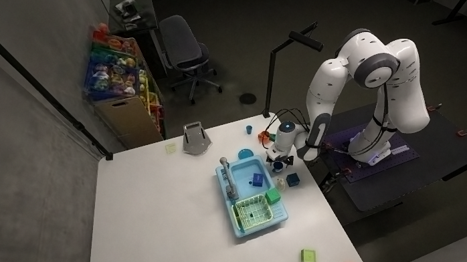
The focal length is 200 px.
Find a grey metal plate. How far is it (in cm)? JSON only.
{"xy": [192, 140], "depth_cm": 129.5}
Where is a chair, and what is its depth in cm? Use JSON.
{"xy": [189, 49], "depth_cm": 211.1}
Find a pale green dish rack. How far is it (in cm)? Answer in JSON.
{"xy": [257, 224], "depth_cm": 91.2}
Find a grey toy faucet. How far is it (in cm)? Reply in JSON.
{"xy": [233, 192], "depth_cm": 94.1}
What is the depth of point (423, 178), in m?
1.020
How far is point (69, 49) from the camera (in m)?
1.321
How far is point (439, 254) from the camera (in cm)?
135.1
